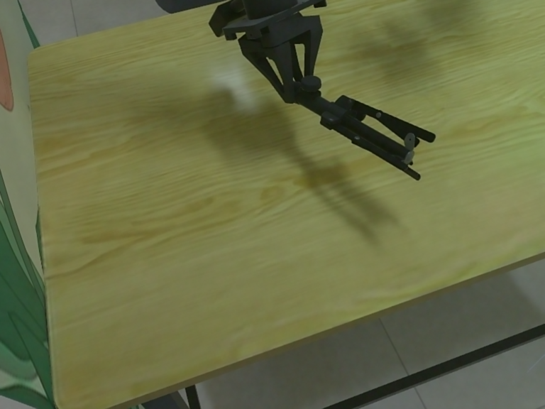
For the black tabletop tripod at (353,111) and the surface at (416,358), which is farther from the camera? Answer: surface at (416,358)
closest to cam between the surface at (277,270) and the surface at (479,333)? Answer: surface at (277,270)
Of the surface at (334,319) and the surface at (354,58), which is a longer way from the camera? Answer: surface at (354,58)
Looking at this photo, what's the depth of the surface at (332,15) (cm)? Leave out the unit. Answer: 82.8
